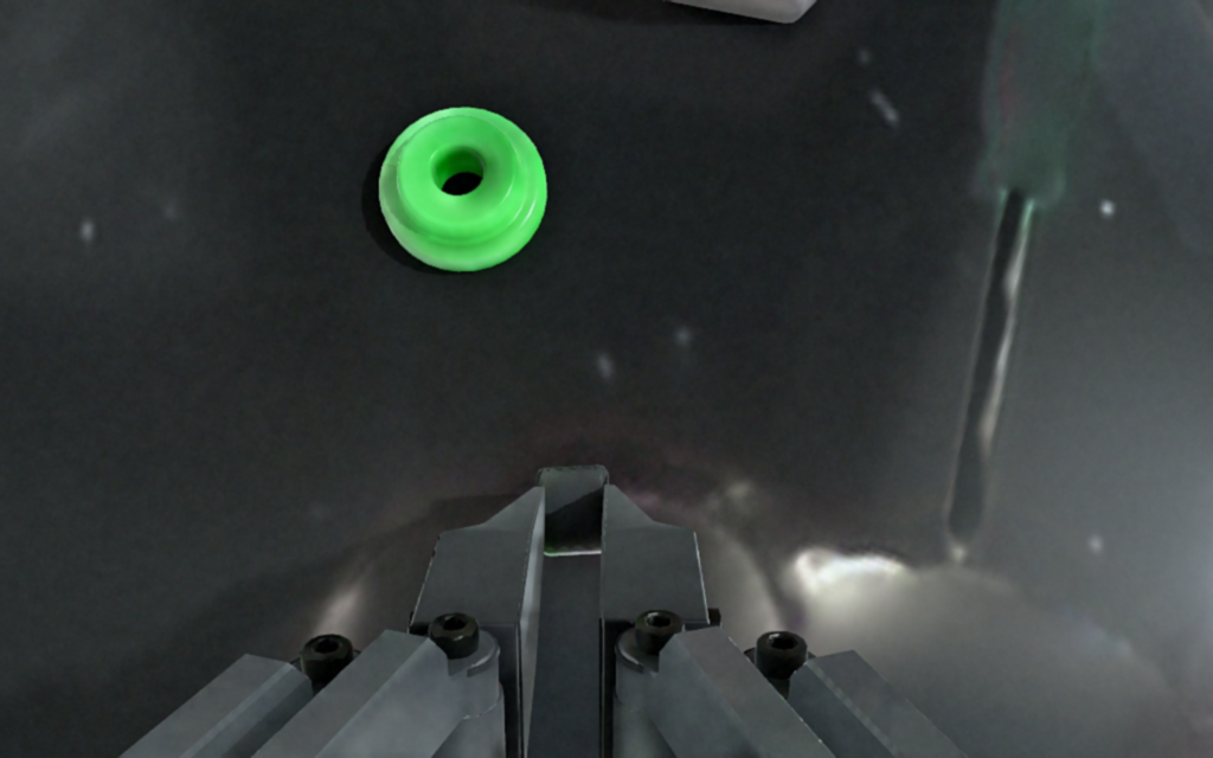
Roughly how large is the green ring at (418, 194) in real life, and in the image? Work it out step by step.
Actual size: about 3.3 cm
Edges: (379, 189), (546, 189)
Size in the image = 546 - 379 = 167 px
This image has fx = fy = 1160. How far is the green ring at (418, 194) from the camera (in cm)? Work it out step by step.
Depth = focal length * actual size / size in the image = 1160 * 3.3 / 167 = 22.9 cm
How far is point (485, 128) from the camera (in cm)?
22.2
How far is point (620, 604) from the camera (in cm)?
13.6
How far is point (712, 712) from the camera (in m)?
0.105
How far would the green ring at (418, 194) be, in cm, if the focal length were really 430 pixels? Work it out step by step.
Depth = focal length * actual size / size in the image = 430 * 3.3 / 167 = 8.5 cm
